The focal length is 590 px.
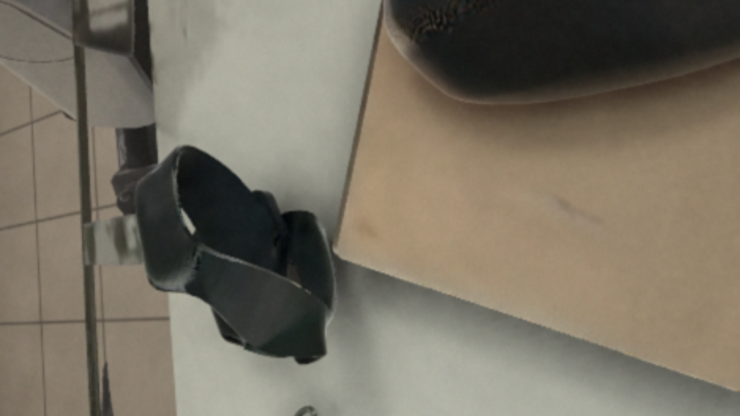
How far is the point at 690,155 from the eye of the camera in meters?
0.140

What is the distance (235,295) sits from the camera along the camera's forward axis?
149 millimetres

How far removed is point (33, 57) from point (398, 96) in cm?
54.1

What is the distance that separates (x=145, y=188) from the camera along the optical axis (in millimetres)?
166

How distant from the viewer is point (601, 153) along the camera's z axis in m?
0.149

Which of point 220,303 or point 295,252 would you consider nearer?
point 220,303

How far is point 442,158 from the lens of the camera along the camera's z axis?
6.65 inches

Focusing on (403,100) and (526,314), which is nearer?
(526,314)

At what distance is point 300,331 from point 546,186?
7.5 centimetres

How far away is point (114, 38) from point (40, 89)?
1.657 feet

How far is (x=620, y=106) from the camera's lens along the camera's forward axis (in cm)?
14.7

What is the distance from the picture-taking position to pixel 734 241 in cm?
13.5

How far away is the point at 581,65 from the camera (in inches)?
5.24

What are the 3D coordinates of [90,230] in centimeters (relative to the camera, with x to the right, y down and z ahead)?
(-13.4, 1.1, 27.0)

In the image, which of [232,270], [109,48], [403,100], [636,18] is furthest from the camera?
[109,48]

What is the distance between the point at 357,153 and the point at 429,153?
0.024 meters

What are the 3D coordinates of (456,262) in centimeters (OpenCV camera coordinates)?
(2.3, 1.5, 16.5)
